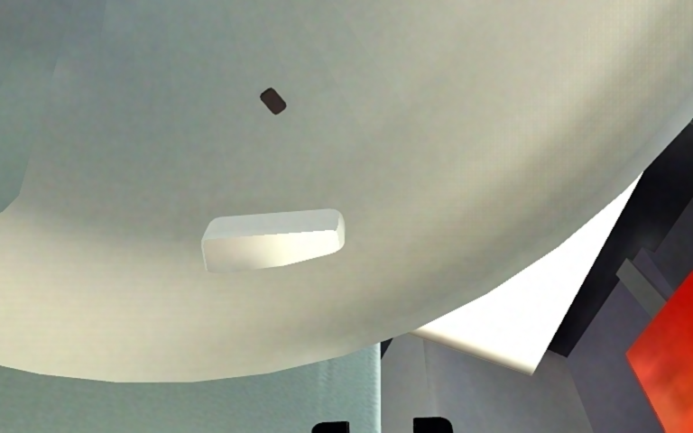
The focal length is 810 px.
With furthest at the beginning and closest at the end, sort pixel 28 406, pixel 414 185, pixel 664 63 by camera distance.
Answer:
pixel 28 406
pixel 414 185
pixel 664 63

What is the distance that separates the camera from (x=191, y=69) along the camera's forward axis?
0.728ft

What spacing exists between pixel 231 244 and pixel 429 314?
0.224 feet

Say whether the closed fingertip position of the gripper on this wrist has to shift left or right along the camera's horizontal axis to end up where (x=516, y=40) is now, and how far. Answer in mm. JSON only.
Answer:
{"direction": "right", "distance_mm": 39}

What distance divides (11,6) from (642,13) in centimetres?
16.3

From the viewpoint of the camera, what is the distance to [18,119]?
0.23 metres

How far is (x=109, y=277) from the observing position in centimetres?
22.0

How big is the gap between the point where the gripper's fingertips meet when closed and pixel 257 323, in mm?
47

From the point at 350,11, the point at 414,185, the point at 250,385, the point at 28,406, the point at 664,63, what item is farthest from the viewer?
the point at 250,385

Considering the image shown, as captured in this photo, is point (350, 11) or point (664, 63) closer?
point (664, 63)

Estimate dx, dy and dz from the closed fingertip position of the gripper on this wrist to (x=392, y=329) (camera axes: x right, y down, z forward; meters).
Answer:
(0.003, -0.026, 0.007)

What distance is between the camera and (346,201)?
0.24 meters

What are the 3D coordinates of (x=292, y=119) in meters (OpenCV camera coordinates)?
(-0.015, -0.028, 0.228)

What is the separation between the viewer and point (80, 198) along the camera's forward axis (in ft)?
0.80

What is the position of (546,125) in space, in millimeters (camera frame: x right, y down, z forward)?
(51, -23, 205)

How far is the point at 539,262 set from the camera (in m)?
0.34

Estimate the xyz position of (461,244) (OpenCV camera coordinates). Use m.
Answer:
(0.027, 0.007, 0.190)

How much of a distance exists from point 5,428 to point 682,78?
35.1cm

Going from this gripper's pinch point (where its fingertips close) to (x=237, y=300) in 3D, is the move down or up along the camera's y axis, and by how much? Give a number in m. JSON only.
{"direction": "up", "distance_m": 0.029}

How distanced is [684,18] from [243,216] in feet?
0.41

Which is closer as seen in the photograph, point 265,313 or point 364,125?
point 265,313

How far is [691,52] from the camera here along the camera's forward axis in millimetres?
162

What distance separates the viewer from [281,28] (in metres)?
0.22

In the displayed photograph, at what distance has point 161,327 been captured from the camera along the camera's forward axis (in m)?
0.20

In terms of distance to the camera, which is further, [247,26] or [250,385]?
[250,385]

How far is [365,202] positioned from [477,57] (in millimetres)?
54
